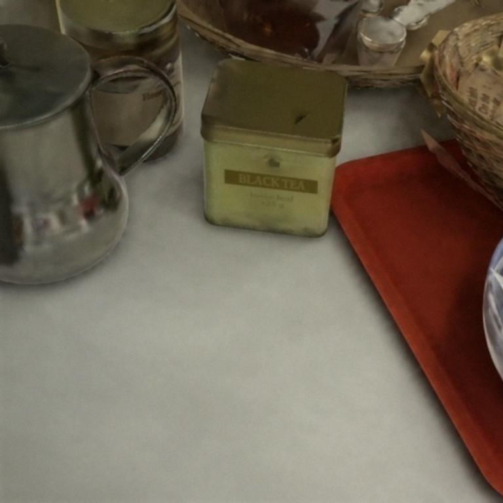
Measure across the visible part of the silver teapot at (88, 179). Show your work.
True size ≈ 12.9 cm
Edges: (88, 55), (88, 268)
Size in pixels = 268 - 55 = 213 px
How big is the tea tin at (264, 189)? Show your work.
True size ≈ 8.2 cm
Edges: (204, 182), (330, 197)
Size in pixels = √((330 - 204)² + (197 - 182)²) = 127 px
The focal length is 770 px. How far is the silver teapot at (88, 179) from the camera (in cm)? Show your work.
Distance = focal length · true size / size in pixels = 770 · 12.9 / 213 = 46.6 cm
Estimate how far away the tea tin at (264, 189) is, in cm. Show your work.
Distance = focal length · true size / size in pixels = 770 · 8.2 / 127 = 49.7 cm
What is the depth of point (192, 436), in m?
0.419
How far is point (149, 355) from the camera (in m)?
0.449
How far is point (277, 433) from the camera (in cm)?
42.6
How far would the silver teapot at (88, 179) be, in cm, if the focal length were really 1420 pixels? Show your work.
Distance = focal length · true size / size in pixels = 1420 · 12.9 / 213 = 86.0 cm
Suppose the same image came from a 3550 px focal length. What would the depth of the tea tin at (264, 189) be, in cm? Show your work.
Distance = focal length · true size / size in pixels = 3550 · 8.2 / 127 = 229.2 cm
